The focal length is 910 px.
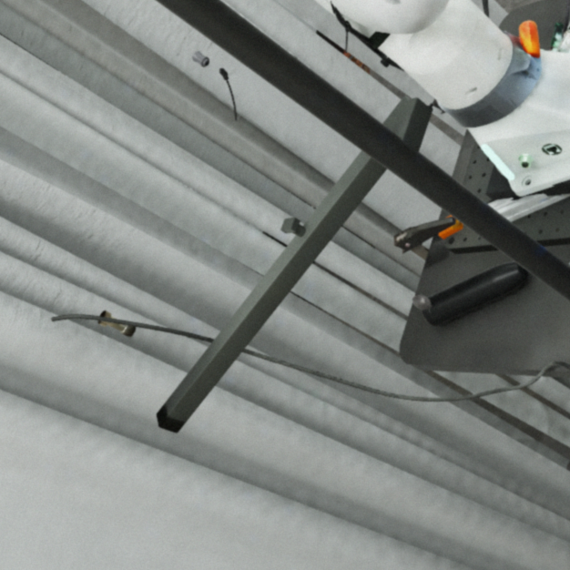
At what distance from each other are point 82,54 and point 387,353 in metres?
0.73

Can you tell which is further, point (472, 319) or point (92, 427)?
point (472, 319)

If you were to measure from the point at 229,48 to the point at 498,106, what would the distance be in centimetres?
48.1

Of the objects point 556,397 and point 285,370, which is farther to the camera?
point 556,397

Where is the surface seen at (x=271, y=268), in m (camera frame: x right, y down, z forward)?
(-0.012, -0.015, 0.829)

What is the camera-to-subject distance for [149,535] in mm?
1119

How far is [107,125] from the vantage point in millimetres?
1345

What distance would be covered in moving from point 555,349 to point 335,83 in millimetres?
811

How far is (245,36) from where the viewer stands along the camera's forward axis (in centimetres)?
65.1

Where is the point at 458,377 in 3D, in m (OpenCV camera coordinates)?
(0.337, 0.180, 1.749)

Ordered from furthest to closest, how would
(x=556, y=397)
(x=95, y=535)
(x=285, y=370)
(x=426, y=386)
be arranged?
(x=556, y=397)
(x=426, y=386)
(x=285, y=370)
(x=95, y=535)

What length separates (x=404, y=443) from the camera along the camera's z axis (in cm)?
143.5

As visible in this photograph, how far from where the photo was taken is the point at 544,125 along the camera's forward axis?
103.5cm

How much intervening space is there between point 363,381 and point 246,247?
0.29 m

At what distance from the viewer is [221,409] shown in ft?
3.86

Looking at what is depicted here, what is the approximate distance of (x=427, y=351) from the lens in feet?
3.97

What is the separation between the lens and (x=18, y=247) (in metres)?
1.14
